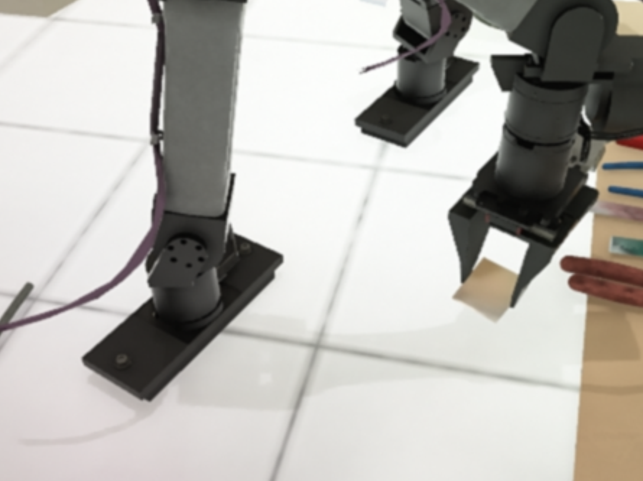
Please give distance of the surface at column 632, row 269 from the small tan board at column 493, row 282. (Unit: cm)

17

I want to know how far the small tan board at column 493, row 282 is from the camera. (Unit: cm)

70

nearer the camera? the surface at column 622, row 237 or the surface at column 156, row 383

surface at column 156, row 383

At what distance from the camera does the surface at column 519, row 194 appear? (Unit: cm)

63

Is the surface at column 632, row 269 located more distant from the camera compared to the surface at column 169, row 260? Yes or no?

Yes.

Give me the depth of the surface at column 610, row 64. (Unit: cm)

55

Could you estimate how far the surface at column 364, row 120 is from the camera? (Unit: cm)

99

